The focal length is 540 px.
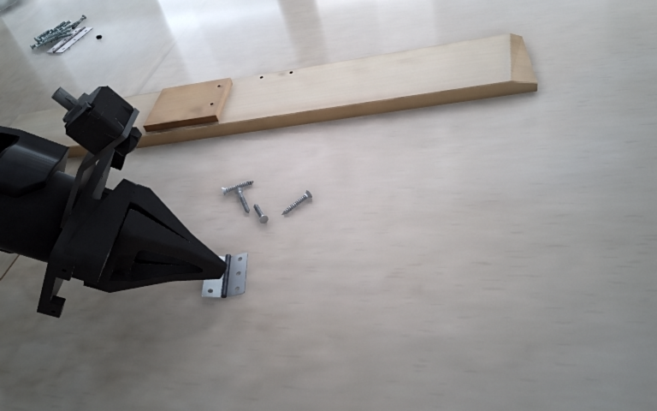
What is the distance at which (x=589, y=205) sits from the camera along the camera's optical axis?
370mm

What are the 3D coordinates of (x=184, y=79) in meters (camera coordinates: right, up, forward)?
(-0.170, 0.149, 0.639)

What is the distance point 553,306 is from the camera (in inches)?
12.68

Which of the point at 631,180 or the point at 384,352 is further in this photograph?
the point at 631,180

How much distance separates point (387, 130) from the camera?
480 mm

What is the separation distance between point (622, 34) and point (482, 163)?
0.213m

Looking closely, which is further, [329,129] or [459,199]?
[329,129]

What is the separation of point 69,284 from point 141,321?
8.7cm

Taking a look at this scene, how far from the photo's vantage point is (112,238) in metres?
0.315

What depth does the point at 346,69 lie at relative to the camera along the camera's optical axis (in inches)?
21.36

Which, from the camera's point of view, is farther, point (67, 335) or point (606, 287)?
point (67, 335)

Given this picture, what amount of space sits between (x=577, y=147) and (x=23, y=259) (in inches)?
18.28

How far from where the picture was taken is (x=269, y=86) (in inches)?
21.81

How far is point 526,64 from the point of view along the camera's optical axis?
1.595ft

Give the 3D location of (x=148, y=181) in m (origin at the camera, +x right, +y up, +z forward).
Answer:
(-0.168, 0.022, 0.507)

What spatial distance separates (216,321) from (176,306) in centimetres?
3.7

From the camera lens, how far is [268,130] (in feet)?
1.715
